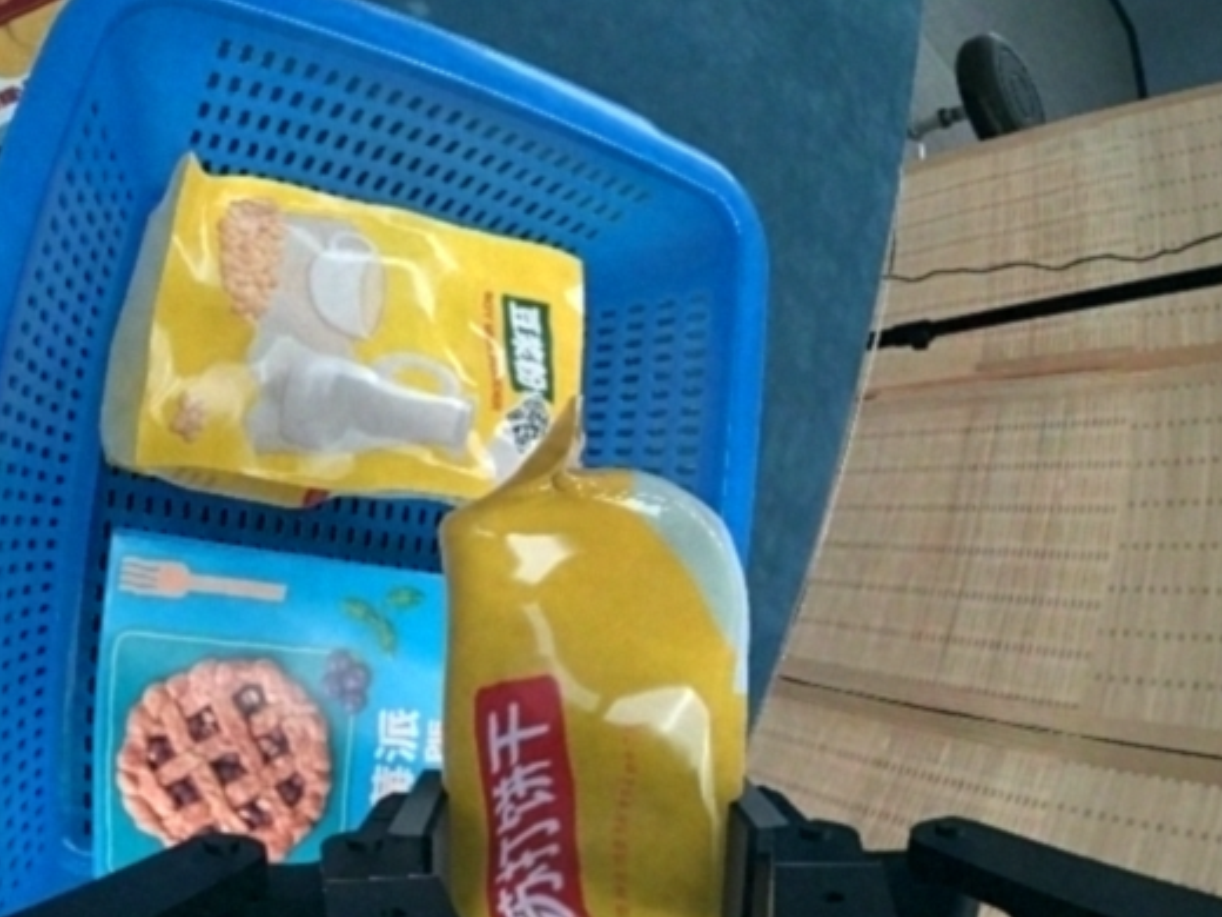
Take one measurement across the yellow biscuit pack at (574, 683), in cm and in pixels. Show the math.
Real size ≈ 4.8 cm
Endpoints: (441, 683), (746, 683)
Size in the image = 746 - 441 = 305 px
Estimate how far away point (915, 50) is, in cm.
58.6
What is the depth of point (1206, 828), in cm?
51.3
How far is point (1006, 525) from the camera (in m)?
0.920
